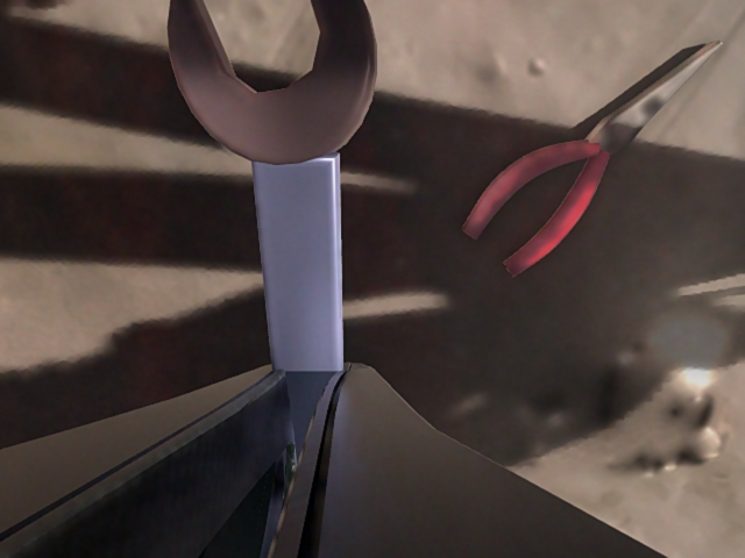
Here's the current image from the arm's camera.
1. To grab the pliers at (622, 122), do I steer left or right?
Right.
2. From the hand camera, give the pliers at (622, 122)'s vertical offset from the gripper centerline.
33 mm up.
3. Compute the distance along the gripper's forward axis from the finger tips to the pliers at (622, 122).
Roughly 214 mm.
